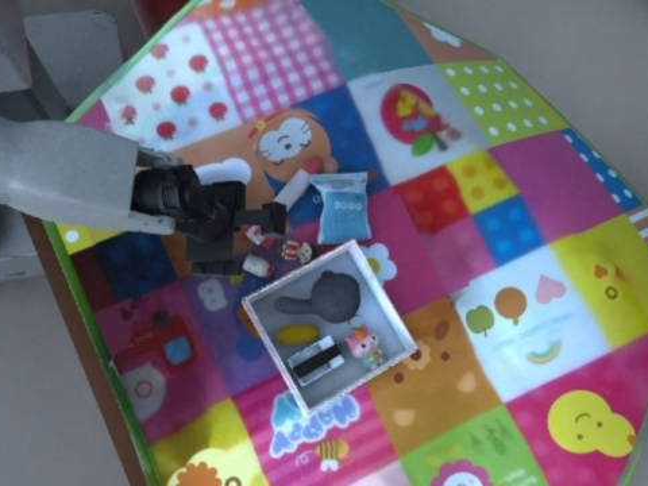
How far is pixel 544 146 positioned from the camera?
128.0 centimetres

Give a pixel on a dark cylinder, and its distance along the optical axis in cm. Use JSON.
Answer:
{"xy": [307, 365], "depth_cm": 105.3}

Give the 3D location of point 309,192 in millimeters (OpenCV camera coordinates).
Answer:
(-23, -84, 1161)

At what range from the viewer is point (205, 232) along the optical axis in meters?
0.897

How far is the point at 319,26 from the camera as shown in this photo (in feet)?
4.061

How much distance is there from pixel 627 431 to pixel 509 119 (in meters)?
0.581

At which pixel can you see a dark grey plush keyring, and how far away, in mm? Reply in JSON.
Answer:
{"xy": [327, 299], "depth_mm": 1051}

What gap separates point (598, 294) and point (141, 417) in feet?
2.474

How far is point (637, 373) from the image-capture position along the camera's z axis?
1.108 meters

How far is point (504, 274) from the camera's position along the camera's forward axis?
3.781 feet

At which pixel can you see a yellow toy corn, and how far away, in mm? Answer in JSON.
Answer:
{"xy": [305, 331], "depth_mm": 1075}

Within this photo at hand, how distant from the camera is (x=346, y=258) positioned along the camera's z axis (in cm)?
113.8

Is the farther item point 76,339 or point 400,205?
point 400,205

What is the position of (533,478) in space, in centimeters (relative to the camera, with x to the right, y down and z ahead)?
(32.9, 36.9, 108.0)

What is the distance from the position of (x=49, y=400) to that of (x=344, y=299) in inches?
32.22

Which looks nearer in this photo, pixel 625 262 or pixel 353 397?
pixel 353 397

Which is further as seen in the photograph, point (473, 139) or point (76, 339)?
point (473, 139)

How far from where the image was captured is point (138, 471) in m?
1.059

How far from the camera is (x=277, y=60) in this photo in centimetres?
119.9

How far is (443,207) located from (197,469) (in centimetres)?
56.9
